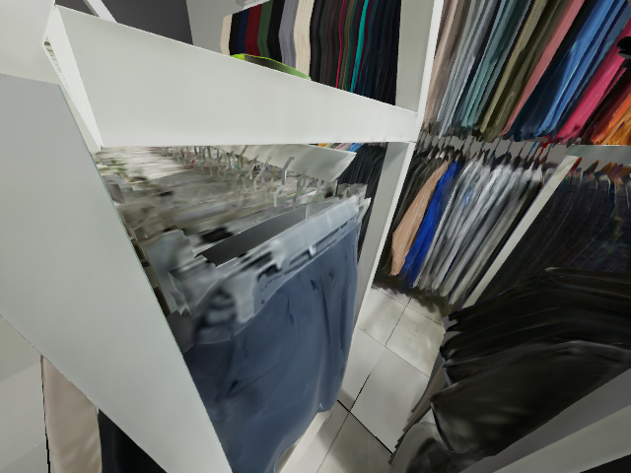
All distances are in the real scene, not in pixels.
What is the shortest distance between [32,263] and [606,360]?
0.449 m

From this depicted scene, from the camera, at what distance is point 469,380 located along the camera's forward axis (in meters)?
0.319

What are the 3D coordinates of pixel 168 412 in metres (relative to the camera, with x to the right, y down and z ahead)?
(-0.090, 0.107, 0.120)

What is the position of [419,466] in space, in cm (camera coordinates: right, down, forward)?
(26.7, 59.1, 50.6)

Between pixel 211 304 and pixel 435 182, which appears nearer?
pixel 211 304

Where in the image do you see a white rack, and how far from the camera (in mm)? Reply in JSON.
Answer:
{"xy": [48, 300], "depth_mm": 63}

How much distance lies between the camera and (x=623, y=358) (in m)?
0.209

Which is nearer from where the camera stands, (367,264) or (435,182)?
(367,264)

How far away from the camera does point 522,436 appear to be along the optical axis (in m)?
0.281

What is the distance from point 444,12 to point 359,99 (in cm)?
121.9

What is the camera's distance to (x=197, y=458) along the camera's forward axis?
0.164 metres

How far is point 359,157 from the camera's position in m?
1.300

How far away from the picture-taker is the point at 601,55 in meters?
0.671

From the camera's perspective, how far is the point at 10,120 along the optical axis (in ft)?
0.154

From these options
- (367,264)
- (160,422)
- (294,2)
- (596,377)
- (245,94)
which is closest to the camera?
(245,94)

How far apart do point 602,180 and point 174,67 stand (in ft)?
4.773

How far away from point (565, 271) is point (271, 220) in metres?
0.553

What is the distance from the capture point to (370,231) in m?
0.384
